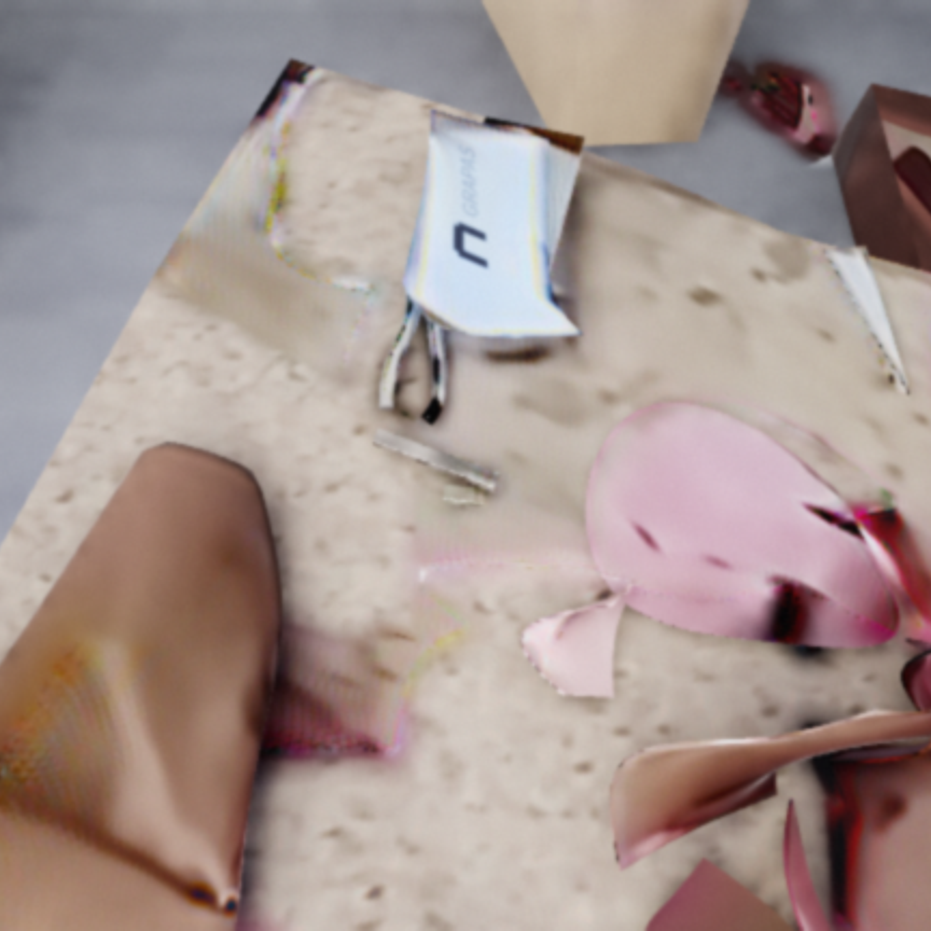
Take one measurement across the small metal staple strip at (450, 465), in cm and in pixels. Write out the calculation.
Actual span: about 10.6 cm
Edge pixels: (375, 436), (497, 483)
Span in the image = sqrt((497 - 375)^2 + (483 - 436)^2) = 131 px
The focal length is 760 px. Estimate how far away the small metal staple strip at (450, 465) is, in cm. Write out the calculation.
Depth = focal length * actual span / span in the image = 760 * 10.6 / 131 = 61.5 cm
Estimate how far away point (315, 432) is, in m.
0.631
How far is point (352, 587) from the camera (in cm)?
58.4
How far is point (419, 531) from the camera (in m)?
0.600
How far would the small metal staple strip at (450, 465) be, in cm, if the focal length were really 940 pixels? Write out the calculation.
Depth = focal length * actual span / span in the image = 940 * 10.6 / 131 = 76.1 cm
